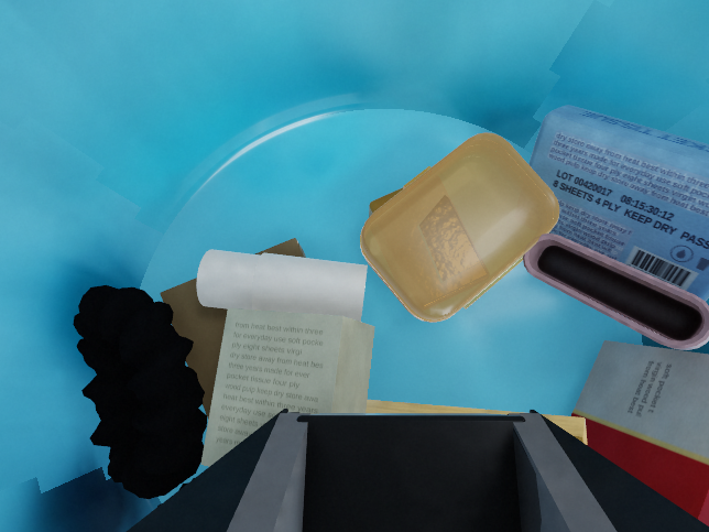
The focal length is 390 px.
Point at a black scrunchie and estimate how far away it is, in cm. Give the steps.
Location: (143, 354)
Edge pixels: (124, 287), (161, 495)
Span in pixels = √((161 − 124)² + (495 − 287)²) = 211 px
True span ≈ 6.9 cm
Depth = focal length × true span / span in pixels = 390 × 6.9 / 211 = 12.8 cm
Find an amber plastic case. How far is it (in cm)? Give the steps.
Location: (450, 259)
Edge pixels: (388, 287), (529, 165)
Span in pixels = √((529 − 388)² + (287 − 165)²) = 186 px
True span ≈ 6.4 cm
Depth = focal length × true span / span in pixels = 390 × 6.4 / 186 = 13.4 cm
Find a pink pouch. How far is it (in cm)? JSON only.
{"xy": [580, 267], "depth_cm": 12.6}
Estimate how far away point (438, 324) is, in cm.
16.9
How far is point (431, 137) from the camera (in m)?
0.180
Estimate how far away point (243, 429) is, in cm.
11.3
